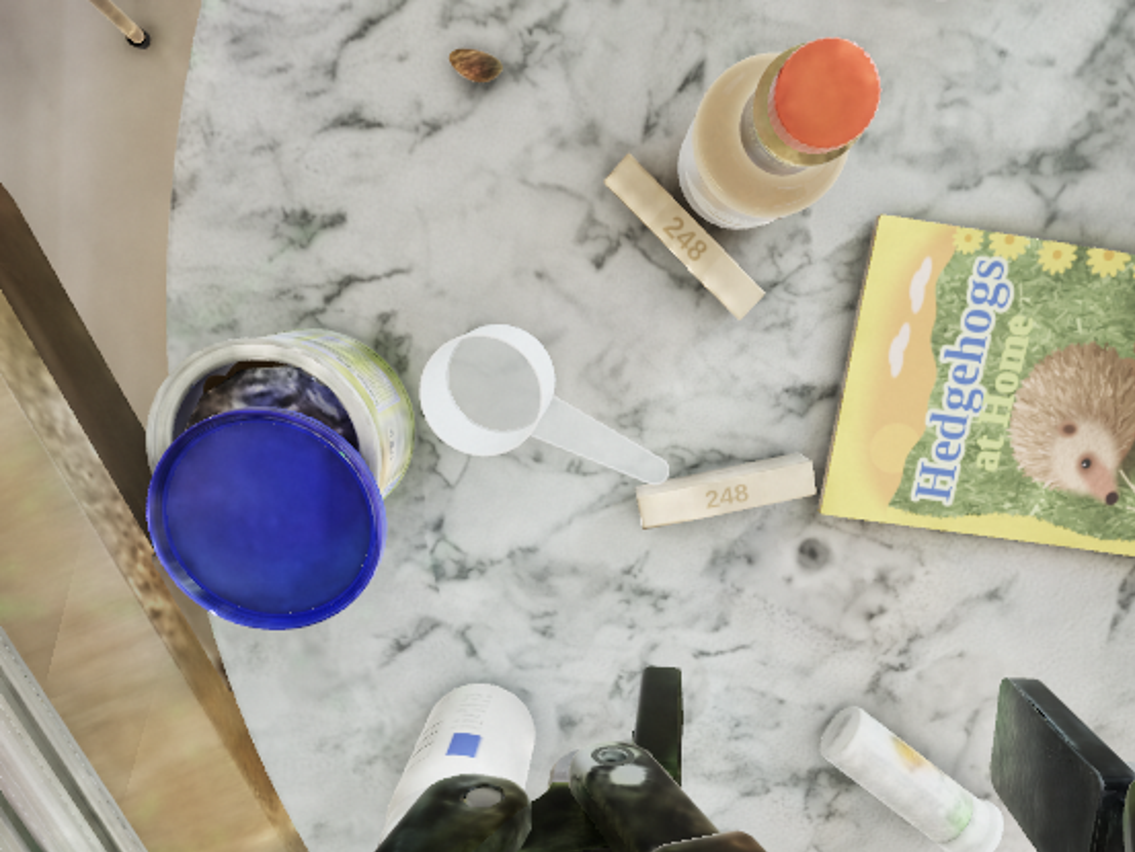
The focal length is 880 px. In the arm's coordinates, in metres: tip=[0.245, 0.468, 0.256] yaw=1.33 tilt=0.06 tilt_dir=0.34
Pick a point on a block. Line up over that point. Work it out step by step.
Block: pixel (719, 265)
Going straight down, the gripper lands at: (718, 451)
Error right in the image ≈ -0.005 m
Error up in the image ≈ 0.080 m
Image right, in the arm's axes = (cos(yaw), sin(yaw)) = (cos(1.33), sin(1.33)) = (0.238, 0.971)
Image up, in the arm's axes = (-sin(yaw), cos(yaw)) = (-0.971, 0.238)
Move = error right · image right + error up · image up = -0.005 · (0.238, 0.971) + 0.080 · (-0.971, 0.238) = (-0.079, 0.014) m
Goal = tip + move = (0.245, 0.468) + (-0.079, 0.014) = (0.166, 0.482) m
Length of the move = √((-0.079)² + 0.014²) = 0.080 m
Lined up before the move (within 0.02 m)? 0.080 ≥ 0.02, so no
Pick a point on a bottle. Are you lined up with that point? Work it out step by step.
Bottle: pixel (729, 175)
Going straight down, the gripper lands at: (718, 451)
Error right in the image ≈ -0.011 m
Error up in the image ≈ 0.107 m
Image right, in the arm's axes = (cos(yaw), sin(yaw)) = (cos(1.33), sin(1.33)) = (0.238, 0.971)
Image up, in the arm's axes = (-sin(yaw), cos(yaw)) = (-0.971, 0.238)
Move = error right · image right + error up · image up = -0.011 · (0.238, 0.971) + 0.107 · (-0.971, 0.238) = (-0.107, 0.015) m
Goal = tip + move = (0.245, 0.468) + (-0.107, 0.015) = (0.138, 0.483) m
Length of the move = √((-0.107)² + 0.015²) = 0.108 m
Lined up (within 0.02 m)? 0.108 ≥ 0.02, so no
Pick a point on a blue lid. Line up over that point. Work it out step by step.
Blue lid: pixel (263, 495)
Going straight down, the gripper lands at: (718, 451)
Error right in the image ≈ -0.175 m
Error up in the image ≈ -0.008 m
Image right, in the arm's axes = (cos(yaw), sin(yaw)) = (cos(1.33), sin(1.33)) = (0.238, 0.971)
Image up, in the arm's axes = (-sin(yaw), cos(yaw)) = (-0.971, 0.238)
Move = error right · image right + error up · image up = -0.175 · (0.238, 0.971) + (-0.008) · (-0.971, 0.238) = (-0.034, -0.172) m
Goal = tip + move = (0.245, 0.468) + (-0.034, -0.172) = (0.211, 0.296) m
Length of the move = √((-0.034)² + (-0.172)²) = 0.175 m
Lined up before the move (within 0.02 m)? 0.175 ≥ 0.02, so no
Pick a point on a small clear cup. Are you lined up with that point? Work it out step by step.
Small clear cup: pixel (497, 413)
Going straight down, the gripper lands at: (718, 451)
Error right in the image ≈ -0.097 m
Error up in the image ≈ 0.015 m
Image right, in the arm's axes = (cos(yaw), sin(yaw)) = (cos(1.33), sin(1.33)) = (0.238, 0.971)
Image up, in the arm's axes = (-sin(yaw), cos(yaw)) = (-0.971, 0.238)
Move = error right · image right + error up · image up = -0.097 · (0.238, 0.971) + 0.015 · (-0.971, 0.238) = (-0.038, -0.091) m
Goal = tip + move = (0.245, 0.468) + (-0.038, -0.091) = (0.207, 0.377) m
Length of the move = √((-0.038)² + (-0.091)²) = 0.099 m
Lined up (within 0.02 m)? 0.099 ≥ 0.02, so no
